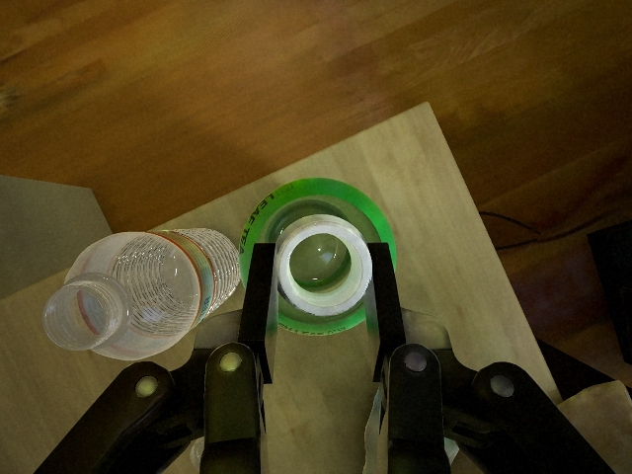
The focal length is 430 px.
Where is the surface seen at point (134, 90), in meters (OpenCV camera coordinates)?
(-0.519, -0.420, 1.233)

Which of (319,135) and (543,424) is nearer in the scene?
(543,424)

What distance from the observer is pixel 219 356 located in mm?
102

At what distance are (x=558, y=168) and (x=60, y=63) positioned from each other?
1.464m

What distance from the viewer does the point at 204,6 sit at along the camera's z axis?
1227mm

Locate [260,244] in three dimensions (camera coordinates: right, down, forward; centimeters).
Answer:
(-1.7, 0.2, 13.3)

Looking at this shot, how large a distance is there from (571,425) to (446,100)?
1273mm

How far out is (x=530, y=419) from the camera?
9.1cm

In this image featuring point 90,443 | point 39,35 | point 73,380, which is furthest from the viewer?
point 39,35

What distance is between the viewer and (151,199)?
1.245 metres

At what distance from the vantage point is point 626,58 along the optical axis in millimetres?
1242

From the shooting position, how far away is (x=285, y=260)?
0.119m

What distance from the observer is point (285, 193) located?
163 millimetres

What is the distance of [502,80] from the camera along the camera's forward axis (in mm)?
1242

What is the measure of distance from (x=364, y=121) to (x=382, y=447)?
1.215 metres

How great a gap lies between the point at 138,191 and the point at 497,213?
1.040 metres
